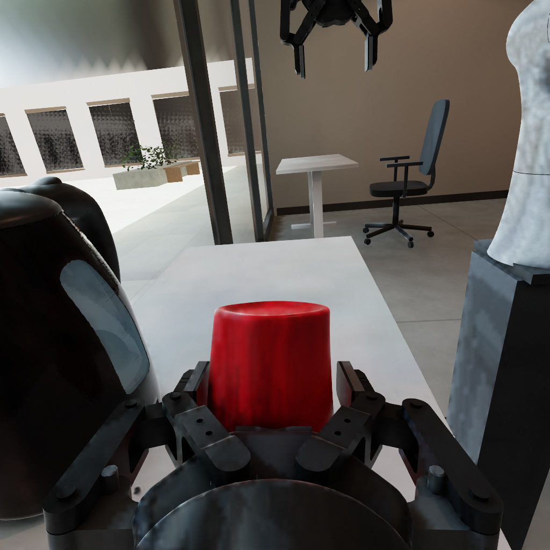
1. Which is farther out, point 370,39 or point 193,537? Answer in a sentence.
Between point 370,39 and point 193,537, the greater distance from the camera belongs to point 370,39.
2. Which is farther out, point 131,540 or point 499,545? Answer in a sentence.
Between point 131,540 and point 499,545, the greater distance from the camera belongs to point 499,545.
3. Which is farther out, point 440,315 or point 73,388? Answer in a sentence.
Between point 440,315 and point 73,388, the greater distance from the camera belongs to point 440,315.
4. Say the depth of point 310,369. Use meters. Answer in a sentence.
From the viewpoint of this photo, point 310,369 is 0.156 metres away.
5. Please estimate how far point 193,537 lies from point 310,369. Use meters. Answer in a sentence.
Measured in 3D, the distance from point 193,537 to point 310,369 is 0.099 metres.
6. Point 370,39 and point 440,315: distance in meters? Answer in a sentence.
Taking depth into account, point 370,39 and point 440,315 are 1.630 metres apart.
